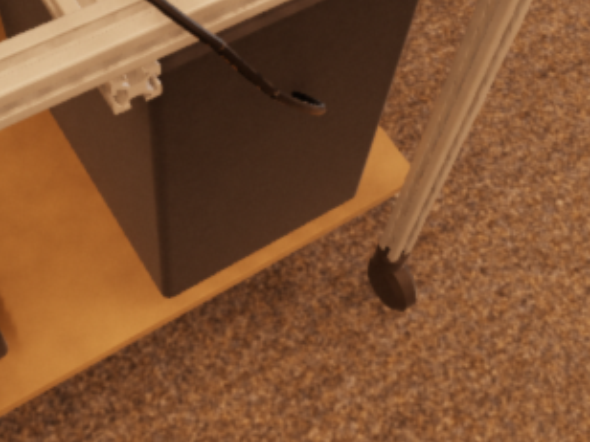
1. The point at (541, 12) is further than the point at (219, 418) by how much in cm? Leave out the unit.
21.6
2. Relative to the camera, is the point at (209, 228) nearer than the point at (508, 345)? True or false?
True.
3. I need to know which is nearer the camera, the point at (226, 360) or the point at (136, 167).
point at (136, 167)
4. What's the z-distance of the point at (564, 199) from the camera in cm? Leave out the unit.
90.4
